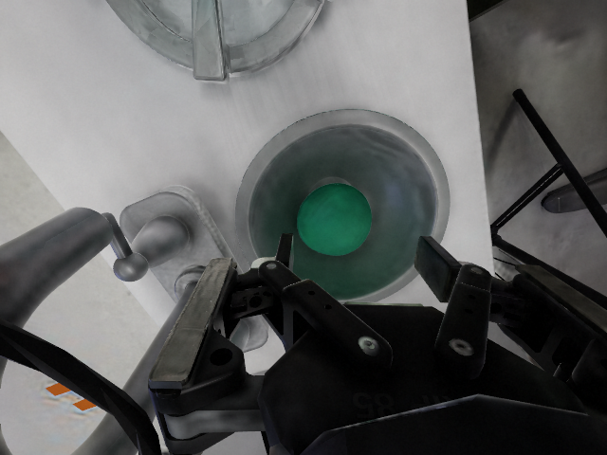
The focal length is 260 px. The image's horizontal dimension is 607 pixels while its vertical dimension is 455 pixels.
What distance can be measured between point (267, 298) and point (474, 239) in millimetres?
187

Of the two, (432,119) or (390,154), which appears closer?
(432,119)

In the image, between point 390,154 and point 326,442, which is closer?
point 326,442

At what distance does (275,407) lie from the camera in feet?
0.208

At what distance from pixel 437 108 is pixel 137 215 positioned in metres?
0.218

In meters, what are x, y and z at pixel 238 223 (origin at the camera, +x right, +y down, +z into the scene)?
(-0.050, -0.003, 0.200)

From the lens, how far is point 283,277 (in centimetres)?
10.9

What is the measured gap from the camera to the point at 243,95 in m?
0.168

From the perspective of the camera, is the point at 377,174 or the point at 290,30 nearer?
the point at 290,30

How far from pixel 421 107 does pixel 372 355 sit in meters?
0.167

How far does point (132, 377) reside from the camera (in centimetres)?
12.5

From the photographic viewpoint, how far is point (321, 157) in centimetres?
23.4

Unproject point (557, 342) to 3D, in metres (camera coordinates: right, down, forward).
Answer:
(0.091, 0.041, 0.093)

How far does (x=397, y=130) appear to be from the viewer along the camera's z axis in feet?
0.577

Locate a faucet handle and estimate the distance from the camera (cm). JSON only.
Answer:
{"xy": [163, 245], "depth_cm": 16.2}

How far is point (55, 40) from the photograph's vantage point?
6.05 inches

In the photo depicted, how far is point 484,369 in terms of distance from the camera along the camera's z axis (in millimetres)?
72

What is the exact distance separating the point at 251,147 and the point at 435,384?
0.164m
